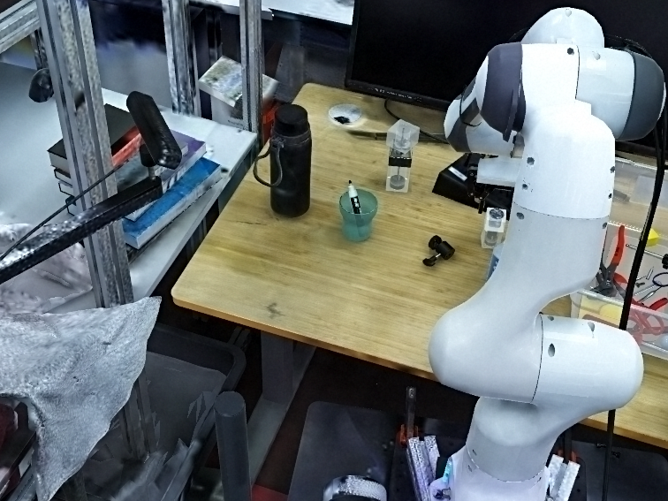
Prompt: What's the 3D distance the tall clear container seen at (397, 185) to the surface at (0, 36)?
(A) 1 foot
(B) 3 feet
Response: B

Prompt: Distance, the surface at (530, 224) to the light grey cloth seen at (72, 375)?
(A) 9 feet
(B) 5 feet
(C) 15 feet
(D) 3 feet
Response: D

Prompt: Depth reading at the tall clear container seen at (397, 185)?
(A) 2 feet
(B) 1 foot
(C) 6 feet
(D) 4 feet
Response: C

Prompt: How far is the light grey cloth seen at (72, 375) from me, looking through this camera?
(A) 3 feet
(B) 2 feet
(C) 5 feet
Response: C

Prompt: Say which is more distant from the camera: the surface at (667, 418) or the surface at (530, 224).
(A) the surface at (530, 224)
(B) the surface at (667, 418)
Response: B

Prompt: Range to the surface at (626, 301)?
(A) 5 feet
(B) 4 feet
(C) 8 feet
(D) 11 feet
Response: B

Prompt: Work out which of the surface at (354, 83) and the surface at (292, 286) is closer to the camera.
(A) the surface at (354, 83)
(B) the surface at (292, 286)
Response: B

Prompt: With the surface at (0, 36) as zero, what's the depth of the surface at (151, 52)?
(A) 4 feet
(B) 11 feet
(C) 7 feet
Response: A

